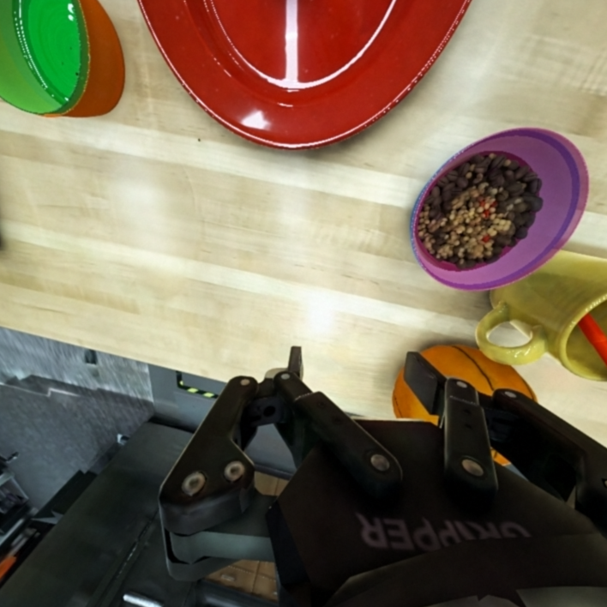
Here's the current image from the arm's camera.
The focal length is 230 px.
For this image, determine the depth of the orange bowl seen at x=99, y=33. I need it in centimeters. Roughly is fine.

19 centimeters.

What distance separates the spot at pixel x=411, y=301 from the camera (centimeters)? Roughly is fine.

28 centimeters.

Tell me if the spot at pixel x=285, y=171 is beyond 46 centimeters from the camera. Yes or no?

No.

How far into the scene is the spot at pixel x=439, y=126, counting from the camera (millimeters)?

210 millimeters.

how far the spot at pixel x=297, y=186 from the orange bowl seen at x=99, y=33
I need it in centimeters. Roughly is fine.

19 centimeters.

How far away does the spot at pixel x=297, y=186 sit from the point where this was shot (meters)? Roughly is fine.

0.25 meters.

